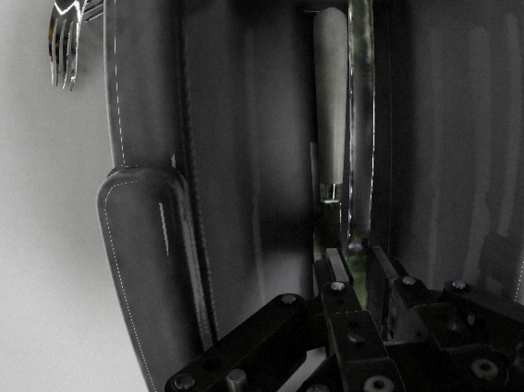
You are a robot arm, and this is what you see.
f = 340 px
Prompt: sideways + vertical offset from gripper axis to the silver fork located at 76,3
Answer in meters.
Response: It's 0.147 meters to the left and 0.147 meters up.

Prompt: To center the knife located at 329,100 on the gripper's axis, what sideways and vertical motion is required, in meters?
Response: To line the gripper up with the knife located at 329,100 in its own frame, it should move 0.010 meters to the left and 0.080 meters up.

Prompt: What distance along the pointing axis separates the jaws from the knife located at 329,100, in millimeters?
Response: 25 millimeters or so.

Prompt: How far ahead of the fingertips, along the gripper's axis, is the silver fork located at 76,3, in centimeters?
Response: The silver fork located at 76,3: 1.8 centimeters.

